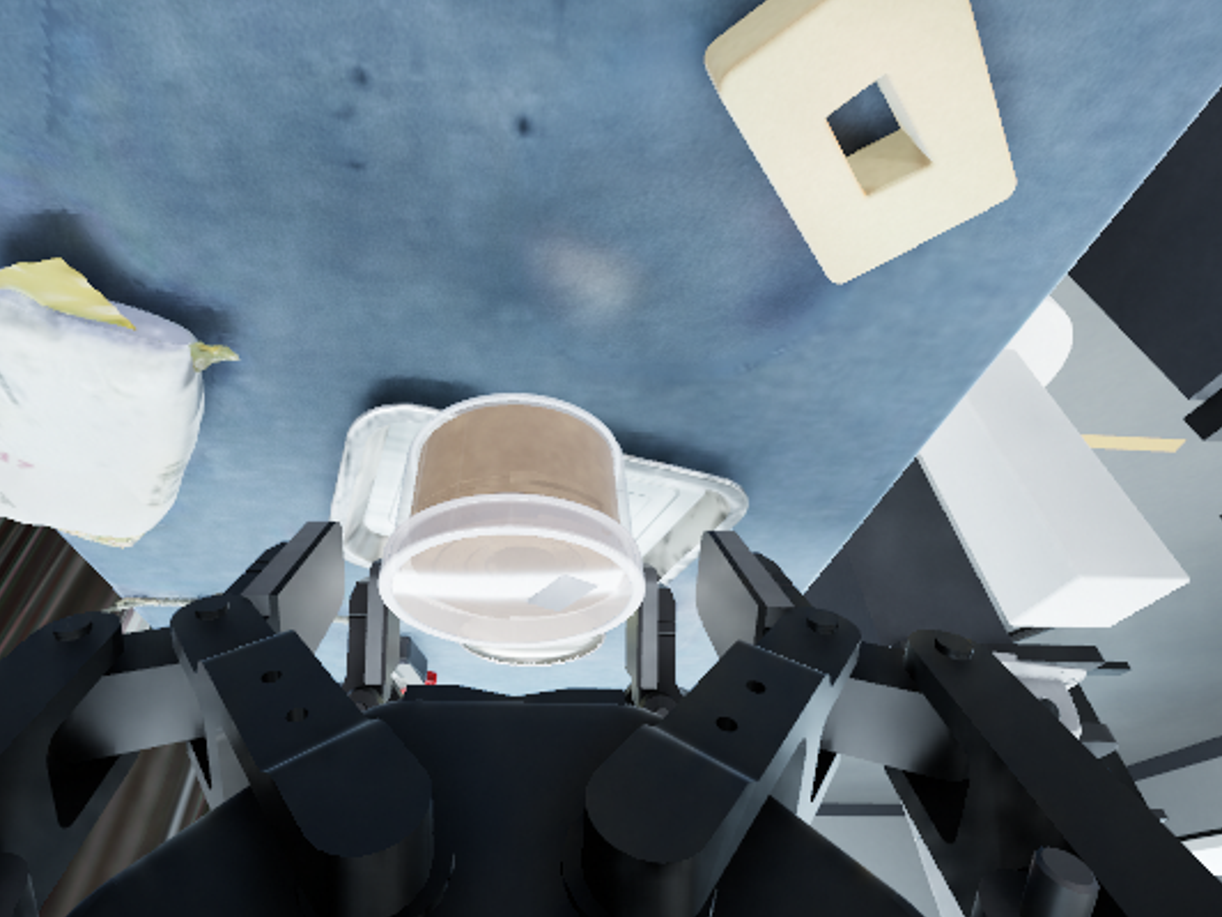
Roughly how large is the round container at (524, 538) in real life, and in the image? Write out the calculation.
Physical size ≈ 7.1 cm
Edges: (395, 520), (631, 520)
Apparent size = 631 - 395 = 236 px
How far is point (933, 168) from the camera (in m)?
0.214
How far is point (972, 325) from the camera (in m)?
0.305
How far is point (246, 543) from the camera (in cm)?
46.6
